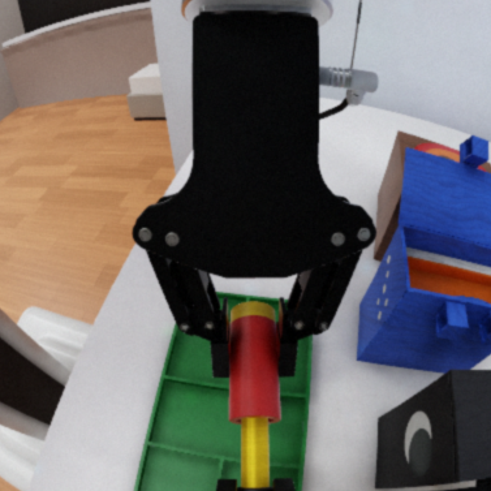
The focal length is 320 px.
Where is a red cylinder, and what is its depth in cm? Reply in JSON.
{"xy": [259, 400], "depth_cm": 12.4}
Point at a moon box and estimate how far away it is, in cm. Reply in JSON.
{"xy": [459, 427], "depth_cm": 10.6}
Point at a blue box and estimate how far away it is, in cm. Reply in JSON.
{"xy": [418, 330], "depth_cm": 18.1}
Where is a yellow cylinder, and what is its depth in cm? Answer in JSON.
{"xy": [252, 439], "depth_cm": 11.9}
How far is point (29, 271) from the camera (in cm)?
124.5
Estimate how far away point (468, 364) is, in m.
0.201
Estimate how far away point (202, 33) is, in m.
0.084
